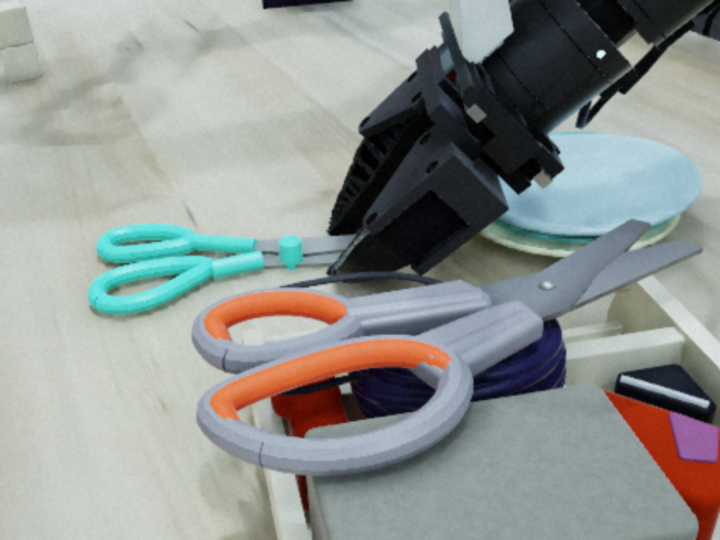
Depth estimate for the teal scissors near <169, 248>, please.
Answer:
0.463 metres
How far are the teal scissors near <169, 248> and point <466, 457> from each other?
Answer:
0.266 metres
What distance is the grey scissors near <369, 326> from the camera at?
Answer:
0.281 metres
